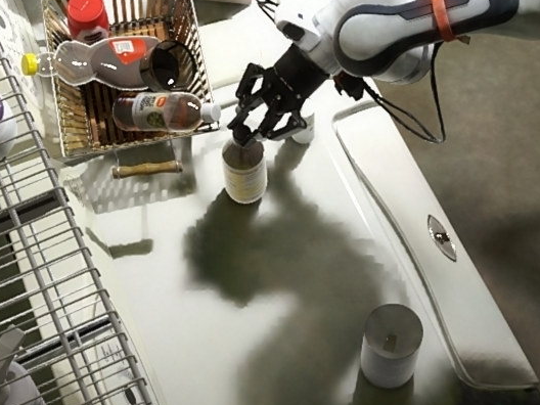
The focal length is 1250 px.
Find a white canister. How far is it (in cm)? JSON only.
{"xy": [379, 360], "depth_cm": 180.8}
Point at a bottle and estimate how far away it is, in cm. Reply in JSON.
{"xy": [252, 177], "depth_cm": 196.9}
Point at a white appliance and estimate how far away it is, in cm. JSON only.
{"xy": [480, 358], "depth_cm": 195.7}
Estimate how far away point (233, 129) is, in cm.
191.0
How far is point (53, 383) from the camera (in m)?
2.817
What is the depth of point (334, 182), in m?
2.079
